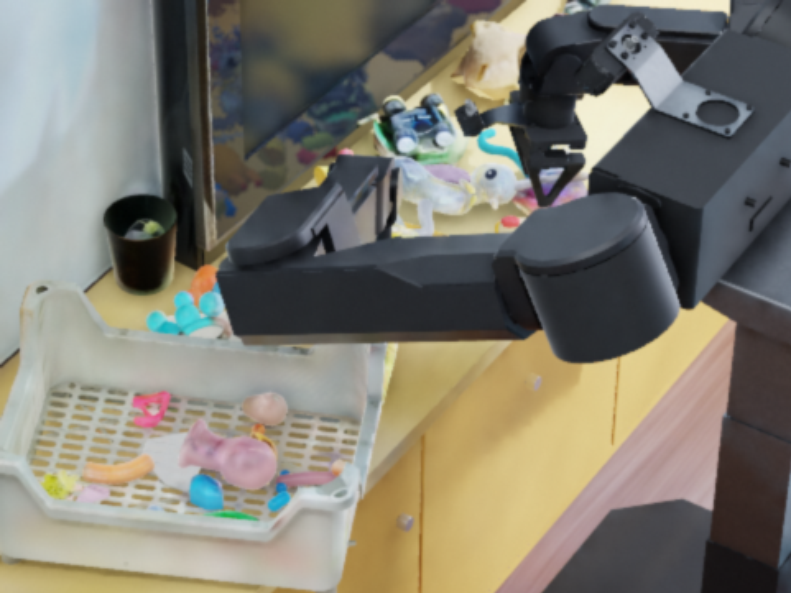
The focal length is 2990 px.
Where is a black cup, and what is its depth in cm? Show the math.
Location: (147, 273)
Edge pixels: (140, 193), (140, 295)
Apparent size = 295 - 193 = 102 px
True size ≈ 11.3 cm
Depth = focal length · true size / apparent size = 2990 · 11.3 / 102 = 331.2 cm
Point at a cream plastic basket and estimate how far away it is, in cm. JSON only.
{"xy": [319, 529], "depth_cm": 292.1}
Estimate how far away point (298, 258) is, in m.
2.776
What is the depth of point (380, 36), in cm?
348.8
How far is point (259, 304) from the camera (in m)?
2.791
